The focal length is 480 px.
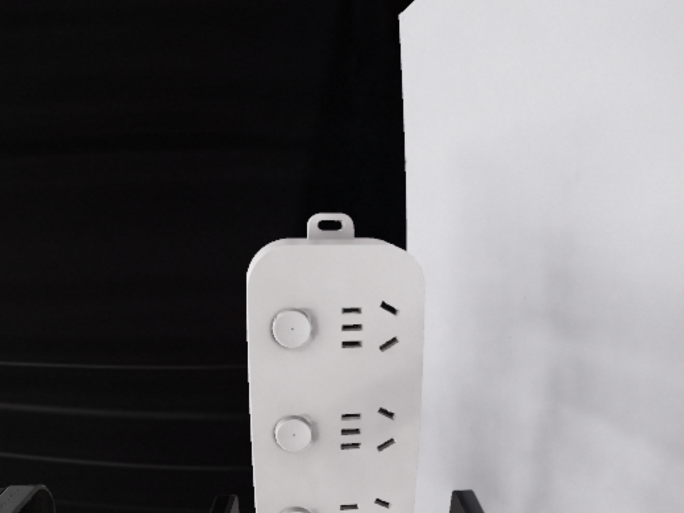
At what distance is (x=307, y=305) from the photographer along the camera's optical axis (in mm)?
173

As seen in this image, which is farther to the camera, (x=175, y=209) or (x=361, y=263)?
(x=175, y=209)

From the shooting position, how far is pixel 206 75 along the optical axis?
119.3 centimetres

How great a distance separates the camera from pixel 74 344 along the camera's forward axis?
1199 millimetres

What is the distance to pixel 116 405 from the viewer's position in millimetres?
1231

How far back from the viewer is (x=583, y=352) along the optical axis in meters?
0.18

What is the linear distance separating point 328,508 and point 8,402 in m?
1.46

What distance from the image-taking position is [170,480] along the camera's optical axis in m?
1.36

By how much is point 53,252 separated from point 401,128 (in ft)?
3.50

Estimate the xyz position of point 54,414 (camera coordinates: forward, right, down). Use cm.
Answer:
(125.7, -90.2, 50.3)

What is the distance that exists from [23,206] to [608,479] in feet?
4.70

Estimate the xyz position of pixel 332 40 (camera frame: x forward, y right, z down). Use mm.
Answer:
(1212, -22, -591)

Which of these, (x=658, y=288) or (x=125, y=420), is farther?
(x=125, y=420)

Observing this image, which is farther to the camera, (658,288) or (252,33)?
(252,33)

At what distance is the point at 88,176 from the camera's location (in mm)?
1195

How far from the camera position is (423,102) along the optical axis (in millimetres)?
322

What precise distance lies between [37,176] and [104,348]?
20.92 inches
